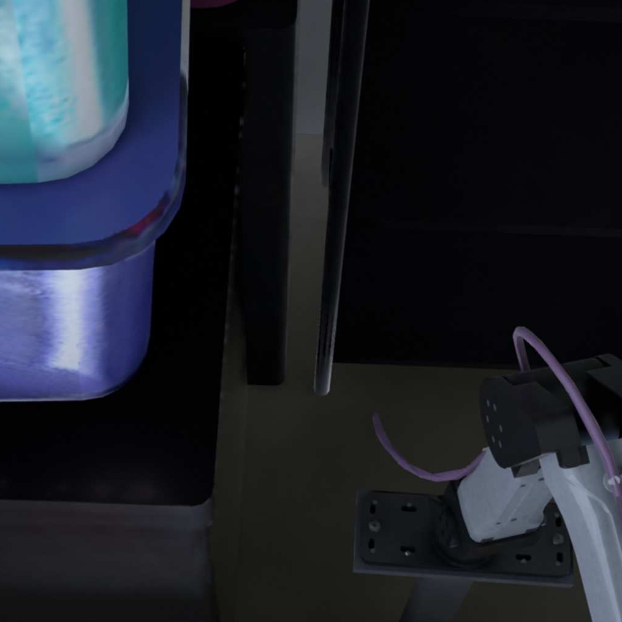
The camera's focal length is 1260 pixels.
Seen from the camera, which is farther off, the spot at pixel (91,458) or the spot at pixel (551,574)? The spot at pixel (551,574).
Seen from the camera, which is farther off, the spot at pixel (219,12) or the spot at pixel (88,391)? The spot at pixel (219,12).
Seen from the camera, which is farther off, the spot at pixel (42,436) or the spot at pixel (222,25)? The spot at pixel (222,25).
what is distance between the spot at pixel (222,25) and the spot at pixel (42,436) Approx. 41 cm.
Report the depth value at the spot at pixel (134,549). Approx. 103 cm.
